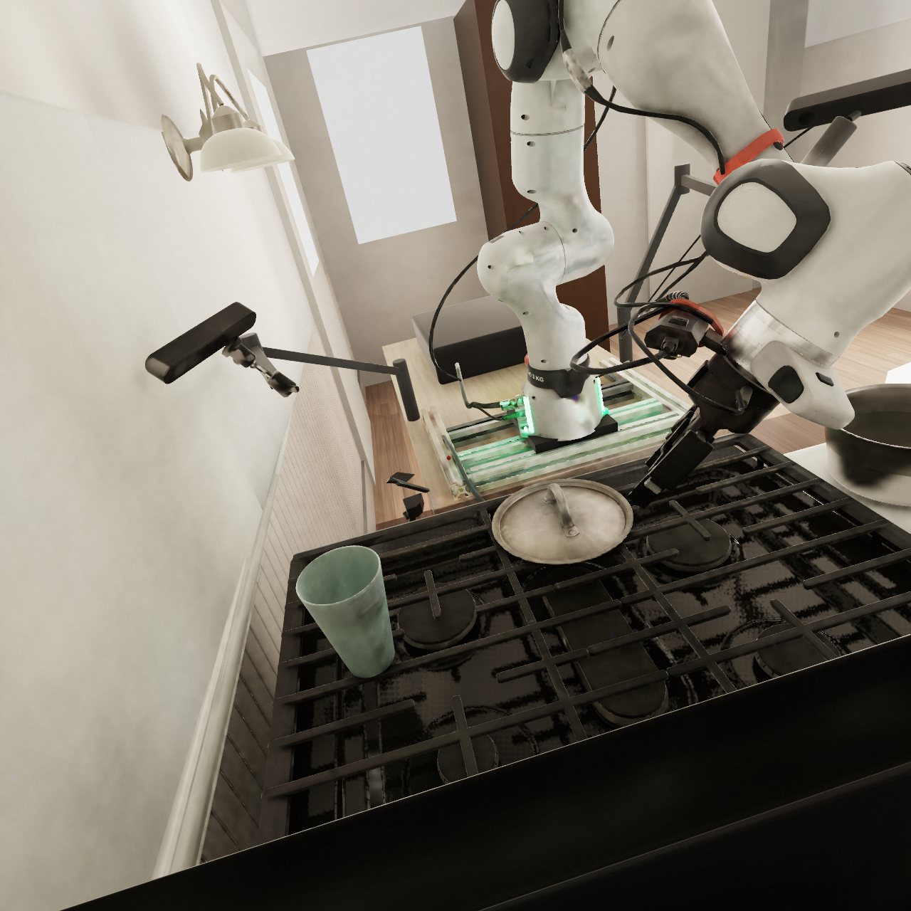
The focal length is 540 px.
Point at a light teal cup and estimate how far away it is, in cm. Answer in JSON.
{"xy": [349, 585], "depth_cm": 61.8}
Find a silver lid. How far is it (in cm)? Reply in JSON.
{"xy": [594, 527], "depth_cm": 73.1}
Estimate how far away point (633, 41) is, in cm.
53.2
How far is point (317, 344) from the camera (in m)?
2.294
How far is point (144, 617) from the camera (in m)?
0.551
